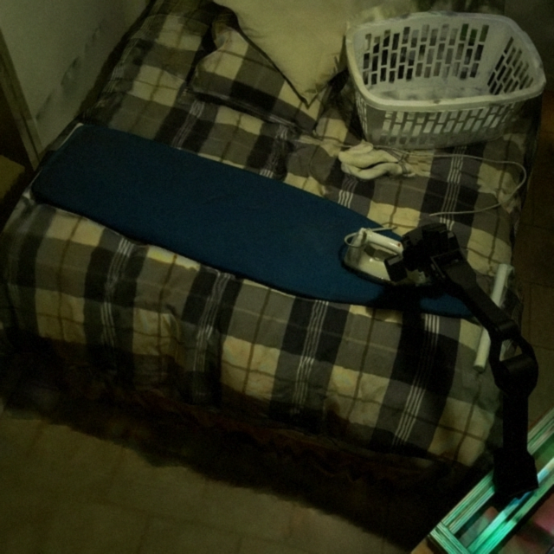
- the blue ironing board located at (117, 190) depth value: 1.91 m
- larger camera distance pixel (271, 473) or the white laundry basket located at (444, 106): pixel (271, 473)
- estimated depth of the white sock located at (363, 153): 2.08 m
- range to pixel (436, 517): 2.15 m
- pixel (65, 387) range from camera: 2.16 m
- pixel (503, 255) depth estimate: 1.93 m
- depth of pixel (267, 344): 1.75 m
